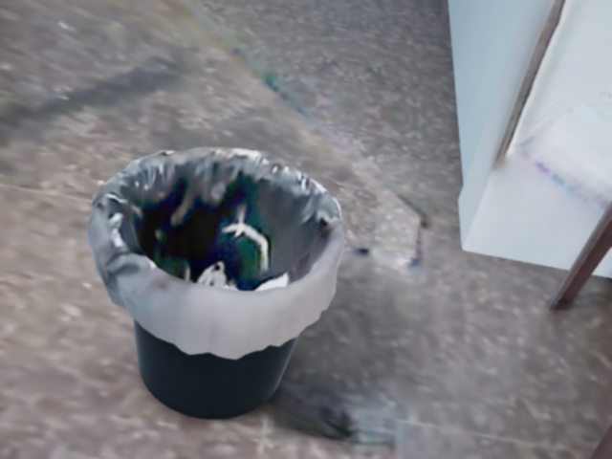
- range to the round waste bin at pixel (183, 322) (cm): 84.8
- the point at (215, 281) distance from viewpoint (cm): 109.8
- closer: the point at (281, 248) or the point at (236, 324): point at (236, 324)
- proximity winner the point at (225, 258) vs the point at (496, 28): point at (225, 258)
